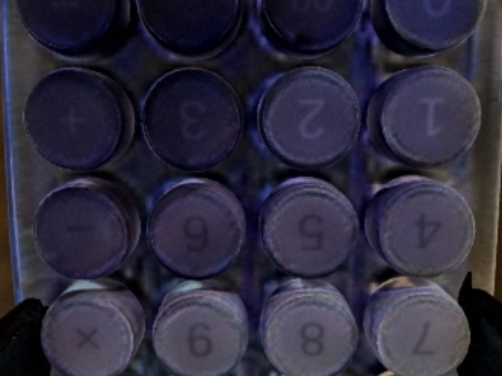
Prompt: Figure out whether the point at column 363, row 234 lies left or right of the hand. Tell me briefly.
Response: Right!

Prompt: The point at column 216, row 36: lateral and vertical shift needed to align the TCP? Tell me briefly.
Response: Translate 0.6 centimetres left and 5.2 centimetres up.

Prompt: Would a 3 centimetres advance of the TCP along its approach vector fall short of the point at column 216, row 36?
Response: no

Prompt: Please estimate how far the point at column 363, row 234 lies ahead of the gripper tips along its pointing axis. Tell me briefly.
Response: Around 0.8 centimetres to go.

